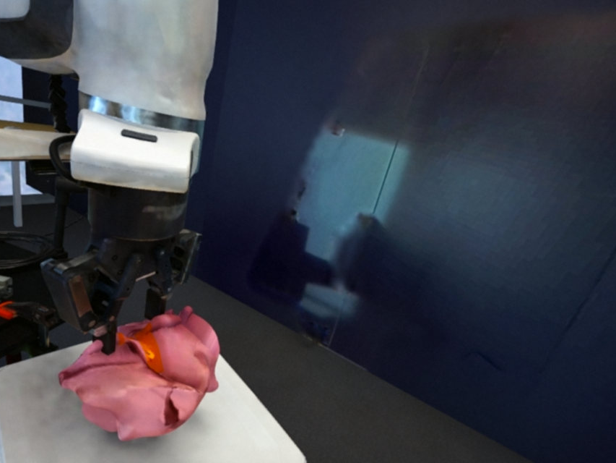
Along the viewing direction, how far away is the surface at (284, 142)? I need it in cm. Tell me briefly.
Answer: 185.5cm or so.
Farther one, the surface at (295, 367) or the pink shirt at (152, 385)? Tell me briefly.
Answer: The surface at (295, 367) is deeper.
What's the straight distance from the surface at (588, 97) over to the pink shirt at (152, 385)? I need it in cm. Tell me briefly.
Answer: About 173.4cm apart.
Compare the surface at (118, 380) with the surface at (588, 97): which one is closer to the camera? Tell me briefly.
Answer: The surface at (118, 380), by the look of it.
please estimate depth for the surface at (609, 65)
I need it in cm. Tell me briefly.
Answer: 115.7cm or so.
